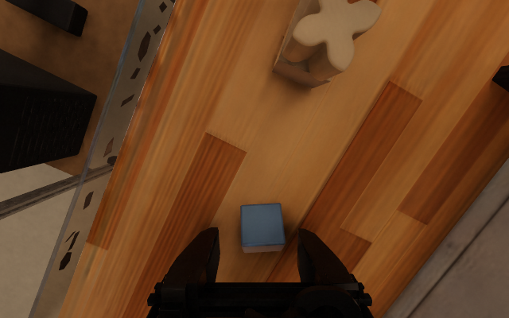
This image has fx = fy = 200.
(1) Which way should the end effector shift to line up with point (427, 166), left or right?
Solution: right
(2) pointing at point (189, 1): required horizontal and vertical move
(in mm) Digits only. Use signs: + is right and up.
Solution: (-40, 148)
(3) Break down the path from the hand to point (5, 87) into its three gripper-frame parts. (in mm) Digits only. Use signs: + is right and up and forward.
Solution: (-365, 122, 188)
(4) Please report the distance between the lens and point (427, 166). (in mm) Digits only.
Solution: 143
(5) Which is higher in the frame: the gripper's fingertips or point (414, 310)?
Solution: the gripper's fingertips
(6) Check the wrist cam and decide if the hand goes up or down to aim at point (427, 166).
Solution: up
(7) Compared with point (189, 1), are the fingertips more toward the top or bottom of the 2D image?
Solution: bottom
